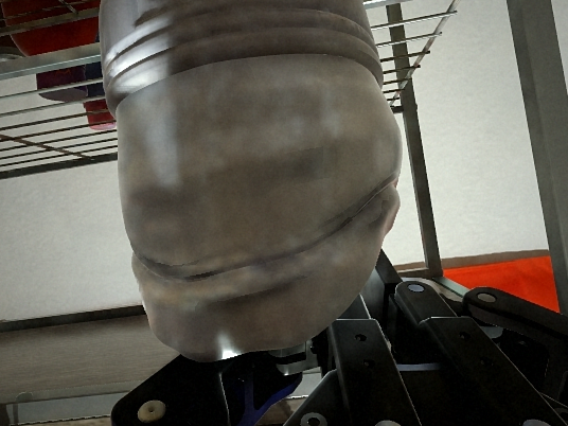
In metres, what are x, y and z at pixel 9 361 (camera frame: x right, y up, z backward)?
(-0.252, -0.136, -0.377)

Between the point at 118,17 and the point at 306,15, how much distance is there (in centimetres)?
4.3

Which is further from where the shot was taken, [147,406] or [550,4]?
[550,4]

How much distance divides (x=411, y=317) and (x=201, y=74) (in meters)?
0.083

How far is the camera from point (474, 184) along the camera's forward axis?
84.1cm

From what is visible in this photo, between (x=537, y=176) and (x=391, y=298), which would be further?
(x=537, y=176)

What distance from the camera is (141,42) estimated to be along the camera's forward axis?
88 millimetres

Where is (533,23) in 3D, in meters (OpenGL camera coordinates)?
(0.125, 0.095, -0.207)

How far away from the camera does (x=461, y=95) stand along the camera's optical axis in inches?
33.24

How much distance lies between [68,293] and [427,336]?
0.988 metres

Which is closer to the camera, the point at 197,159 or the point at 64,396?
the point at 197,159

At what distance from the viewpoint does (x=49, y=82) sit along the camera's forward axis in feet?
1.991

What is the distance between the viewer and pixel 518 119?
0.833 m

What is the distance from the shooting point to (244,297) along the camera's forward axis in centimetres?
8.8

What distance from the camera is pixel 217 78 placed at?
8.6cm

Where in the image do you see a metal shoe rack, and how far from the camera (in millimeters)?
[96,357], 350 millimeters

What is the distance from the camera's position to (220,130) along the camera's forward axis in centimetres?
8.6

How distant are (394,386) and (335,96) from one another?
0.061 meters
